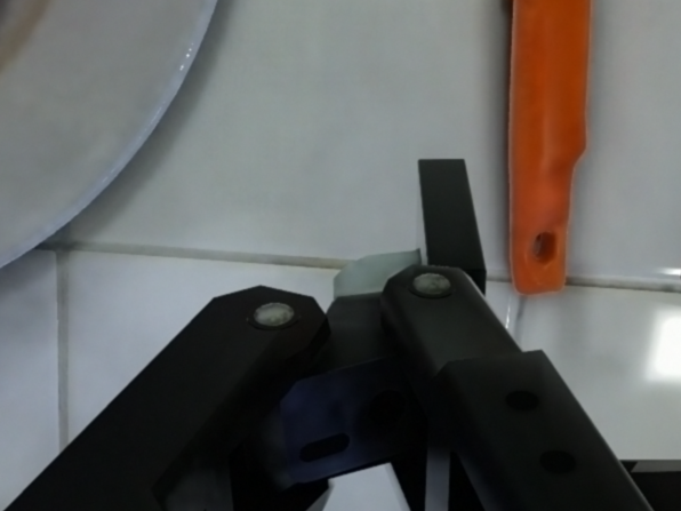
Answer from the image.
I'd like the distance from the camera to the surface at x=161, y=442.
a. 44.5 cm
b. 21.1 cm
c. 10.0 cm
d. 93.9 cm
c. 10.0 cm
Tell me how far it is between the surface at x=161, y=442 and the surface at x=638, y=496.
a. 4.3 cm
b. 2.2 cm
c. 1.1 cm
a. 4.3 cm
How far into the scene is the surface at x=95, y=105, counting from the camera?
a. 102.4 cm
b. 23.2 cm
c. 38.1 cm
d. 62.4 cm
b. 23.2 cm
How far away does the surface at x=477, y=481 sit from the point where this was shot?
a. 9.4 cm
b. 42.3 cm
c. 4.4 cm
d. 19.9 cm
a. 9.4 cm
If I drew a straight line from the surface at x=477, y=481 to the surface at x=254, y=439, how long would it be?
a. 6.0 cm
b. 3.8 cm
b. 3.8 cm
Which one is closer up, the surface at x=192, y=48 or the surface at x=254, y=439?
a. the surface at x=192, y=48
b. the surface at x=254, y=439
b. the surface at x=254, y=439
